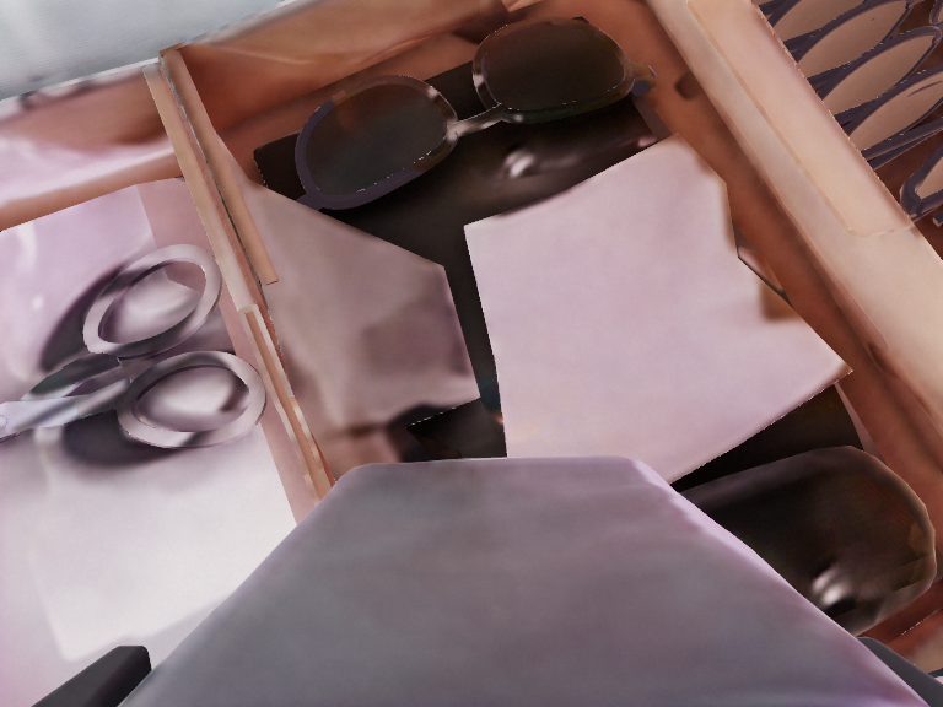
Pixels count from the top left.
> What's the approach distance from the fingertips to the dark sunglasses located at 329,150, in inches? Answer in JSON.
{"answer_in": 10.7}
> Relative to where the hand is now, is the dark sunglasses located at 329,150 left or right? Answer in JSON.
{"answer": "left"}
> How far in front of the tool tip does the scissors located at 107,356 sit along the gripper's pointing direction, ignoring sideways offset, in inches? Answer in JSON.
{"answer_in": 8.0}
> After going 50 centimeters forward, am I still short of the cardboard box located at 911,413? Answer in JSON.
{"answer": false}
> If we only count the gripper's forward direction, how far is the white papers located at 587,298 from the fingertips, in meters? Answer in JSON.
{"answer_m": 0.225}
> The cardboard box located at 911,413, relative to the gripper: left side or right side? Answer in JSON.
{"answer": "right"}
